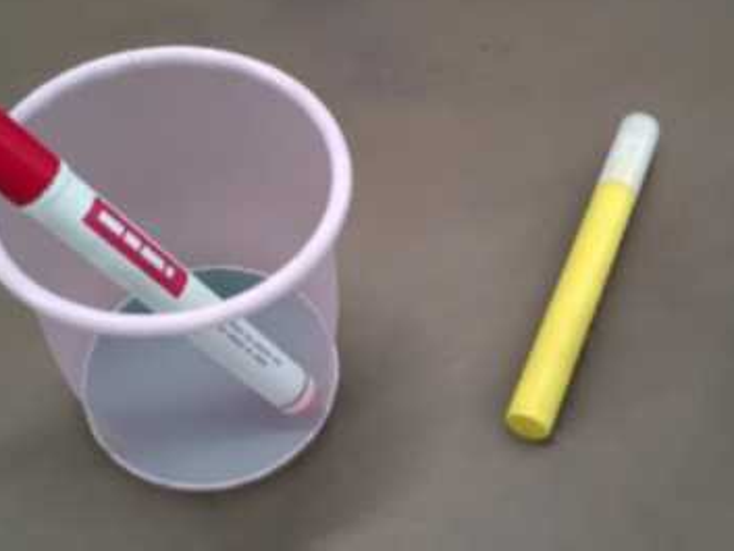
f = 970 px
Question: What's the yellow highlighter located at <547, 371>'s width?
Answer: I'd say 1.4 cm.

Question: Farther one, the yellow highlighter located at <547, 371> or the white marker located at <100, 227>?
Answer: It's the yellow highlighter.

